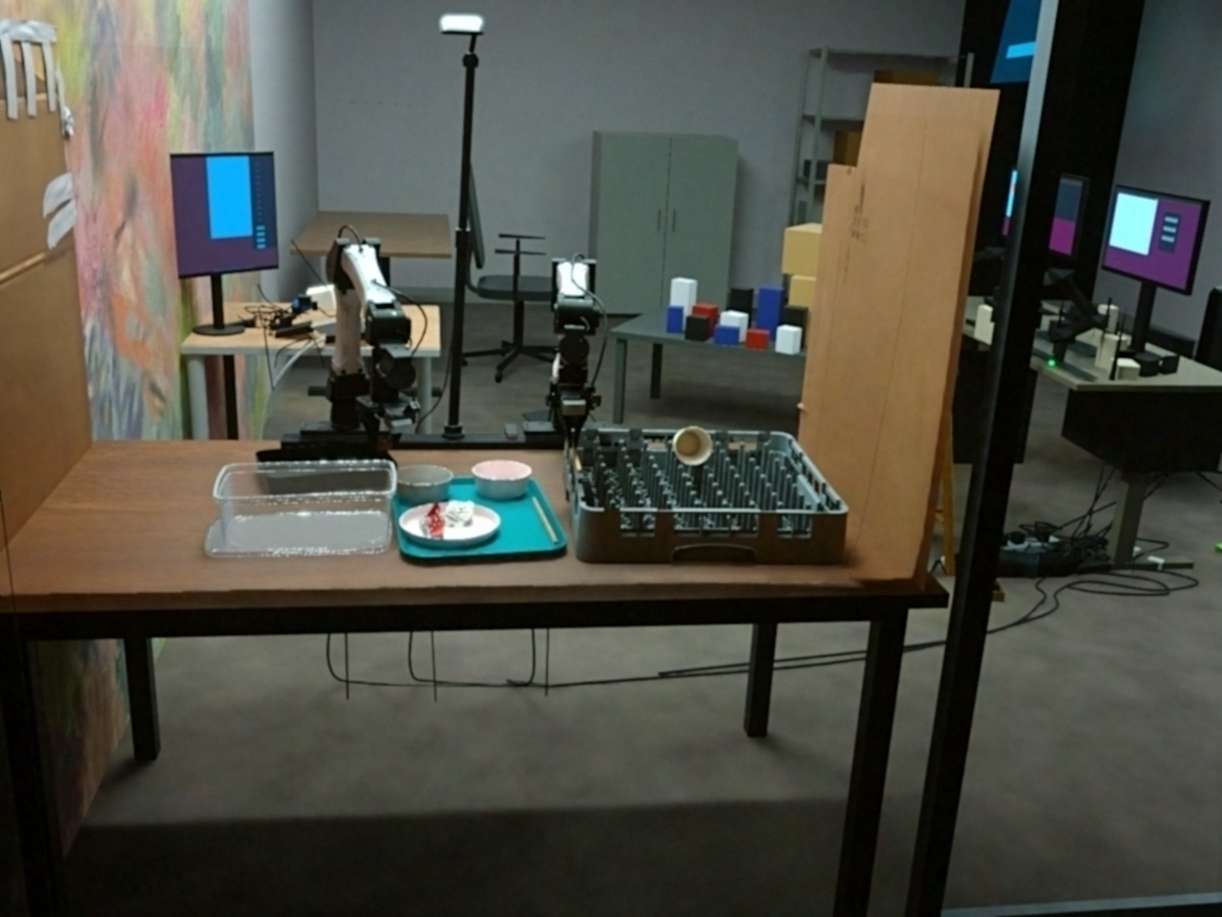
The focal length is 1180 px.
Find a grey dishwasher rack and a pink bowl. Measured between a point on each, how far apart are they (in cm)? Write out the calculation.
Grey dishwasher rack: at (786, 522), depth ≈ 226.9 cm
Pink bowl: at (514, 485), depth ≈ 237.3 cm
Difference in the image plane ≈ 53.8 cm
Depth difference = 237.3 - 226.9 = 10.4 cm
Distance = √(difference in the image plane² + depth difference²) = √(53.8² + 10.4²) = 54.8 cm
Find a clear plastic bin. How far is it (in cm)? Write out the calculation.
Pixel: (335, 507)
Edge pixels: (218, 506), (391, 501)
Size in the image = √((391 - 218)² + (506 - 501)²) = 173 px
True size ≈ 29.6 cm
Depth = focal length × true size / size in the image = 1180 × 29.6 / 173 = 201.9 cm
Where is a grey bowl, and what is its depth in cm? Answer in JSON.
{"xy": [408, 492], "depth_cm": 232.0}
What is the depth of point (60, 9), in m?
2.399
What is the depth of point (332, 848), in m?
2.494
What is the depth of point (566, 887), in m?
2.409
